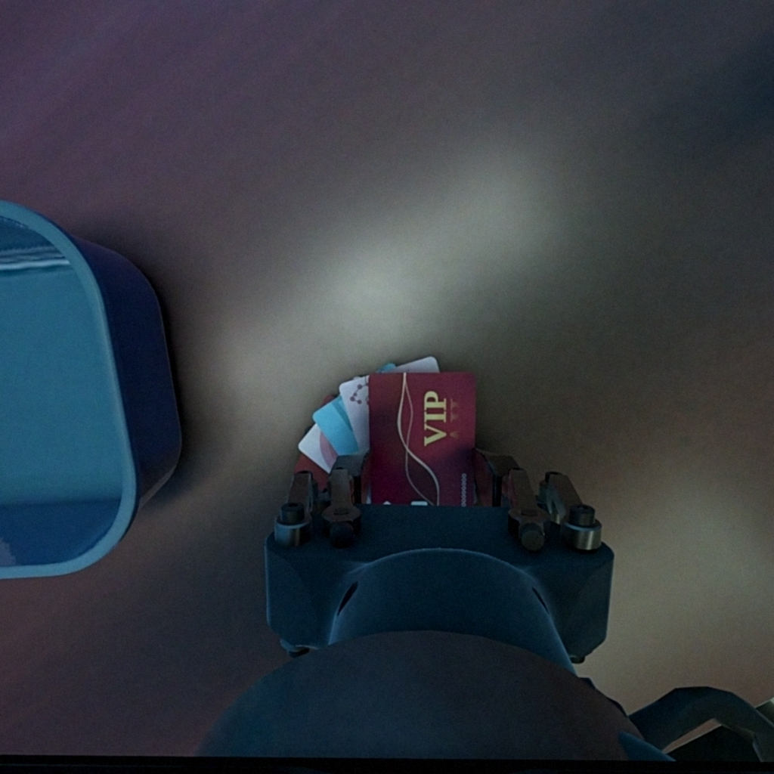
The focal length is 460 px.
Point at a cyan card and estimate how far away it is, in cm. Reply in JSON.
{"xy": [338, 417], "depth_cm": 25.3}
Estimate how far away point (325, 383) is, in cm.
26.1
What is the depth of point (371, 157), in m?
0.239
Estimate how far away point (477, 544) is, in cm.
12.3
